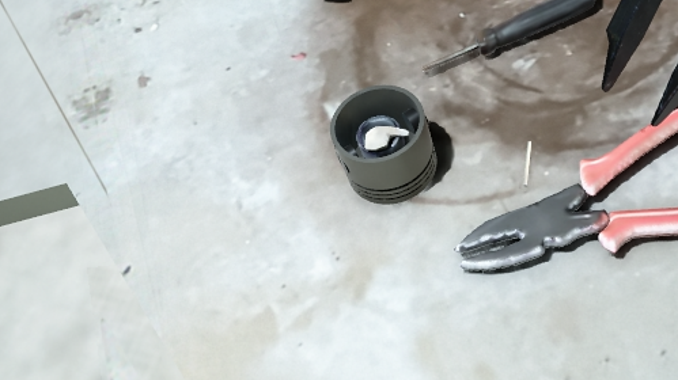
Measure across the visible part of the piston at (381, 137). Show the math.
Physical span: about 7.8 cm
Edges: (362, 89), (407, 200)
Apparent span = sqrt((407 - 362)^2 + (200 - 89)^2) = 120 px
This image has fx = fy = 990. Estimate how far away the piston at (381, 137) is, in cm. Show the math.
Distance = focal length * physical span / apparent span = 990 * 7.8 / 120 = 64.3 cm
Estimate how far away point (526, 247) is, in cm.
59.0
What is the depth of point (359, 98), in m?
0.64
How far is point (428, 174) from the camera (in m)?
0.64
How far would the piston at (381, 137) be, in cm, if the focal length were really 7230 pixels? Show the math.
Distance = focal length * physical span / apparent span = 7230 * 7.8 / 120 = 469.9 cm
